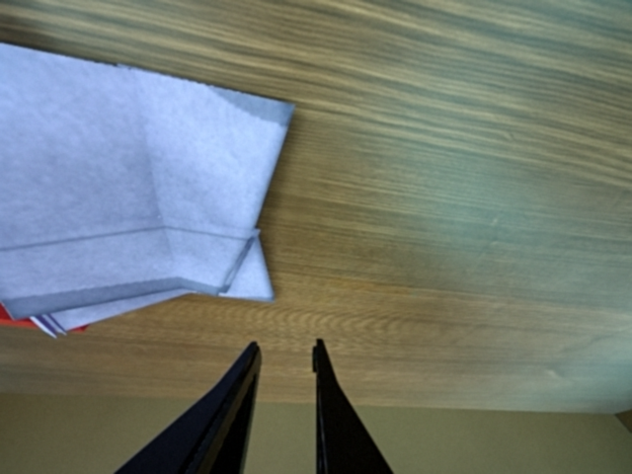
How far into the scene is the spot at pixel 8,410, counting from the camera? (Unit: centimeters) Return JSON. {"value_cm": 35.2}
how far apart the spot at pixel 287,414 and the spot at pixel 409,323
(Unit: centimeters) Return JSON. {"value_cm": 34.4}
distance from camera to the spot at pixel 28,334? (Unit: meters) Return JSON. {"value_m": 0.244}
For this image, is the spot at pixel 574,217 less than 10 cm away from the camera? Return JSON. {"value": false}
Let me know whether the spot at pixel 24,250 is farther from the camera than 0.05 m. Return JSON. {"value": true}
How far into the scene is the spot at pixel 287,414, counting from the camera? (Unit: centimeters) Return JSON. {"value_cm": 40.7}
